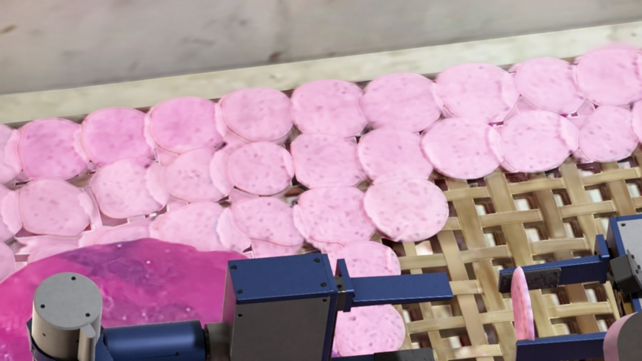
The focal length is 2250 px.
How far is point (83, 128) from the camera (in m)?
2.246
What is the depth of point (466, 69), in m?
2.298
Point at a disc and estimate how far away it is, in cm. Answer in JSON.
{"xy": [470, 82], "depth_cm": 228.6}
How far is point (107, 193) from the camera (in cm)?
220.2
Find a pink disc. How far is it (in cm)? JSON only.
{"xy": [337, 223], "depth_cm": 217.2}
